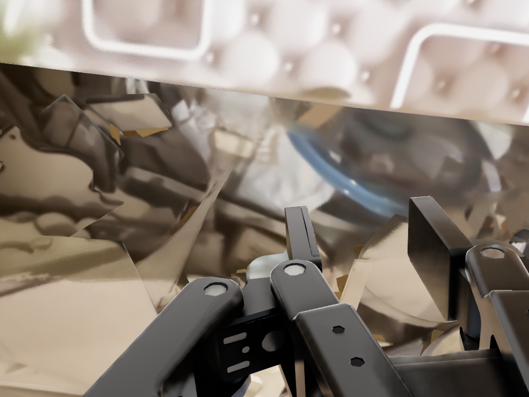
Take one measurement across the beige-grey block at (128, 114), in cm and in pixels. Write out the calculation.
True size ≈ 5.9 cm
Edges: (128, 94), (129, 130)
Apparent size = √((129 − 128)² + (130 − 94)²) = 36 px
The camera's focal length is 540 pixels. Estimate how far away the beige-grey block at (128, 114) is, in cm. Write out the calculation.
Distance from the camera = focal length × true size ÷ apparent size = 540 × 5.9 ÷ 36 = 88.5 cm
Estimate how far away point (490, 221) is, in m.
0.982
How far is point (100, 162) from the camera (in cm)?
92.3
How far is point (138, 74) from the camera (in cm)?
36.3
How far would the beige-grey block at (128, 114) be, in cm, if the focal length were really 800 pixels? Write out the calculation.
Distance from the camera = focal length × true size ÷ apparent size = 800 × 5.9 ÷ 36 = 131.1 cm
